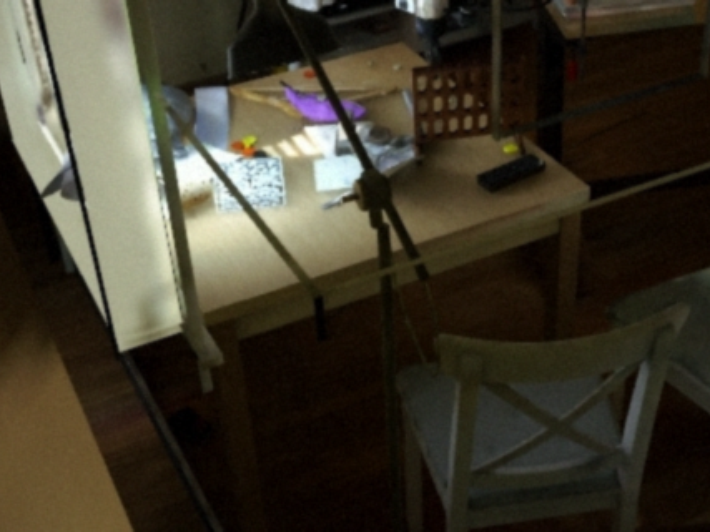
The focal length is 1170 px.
**Find the distance between the brown game rack seen at 429,83 and the camera. (in m) Round it. Reply in plain English.**
The camera is 2.6 m from the brown game rack seen at 429,83.

**Need the closer of the white square panel seen at 233,172 and the chair seen at 504,456 to the camera. Reply in plain English.**
The chair is closest.

**I'd like to know how much farther the surface at 73,321 is than the surface at 140,42 from where the camera is. (in m) Round it. Reply in plain English.**
The gap is 1.7 m.

**Roughly how far is the brown game rack seen at 429,83 from the white square panel seen at 233,172 in the actual scene? (in m) Round it. Reply in plain English.**
About 0.5 m.

**What depth does the camera see the surface at 236,128 at? (in m) Round it. Reply in plain English.**
Somewhere near 2.9 m.

**Tell me how far into the scene the surface at 670,228 sits, measured from the camera. (in m) Round it. Reply in plain English.**
Looks like 3.7 m.

**Between the chair seen at 504,456 and the surface at 236,128, what's the distance? (in m) Round it. Reply in plain English.**
About 1.2 m, straight-line.

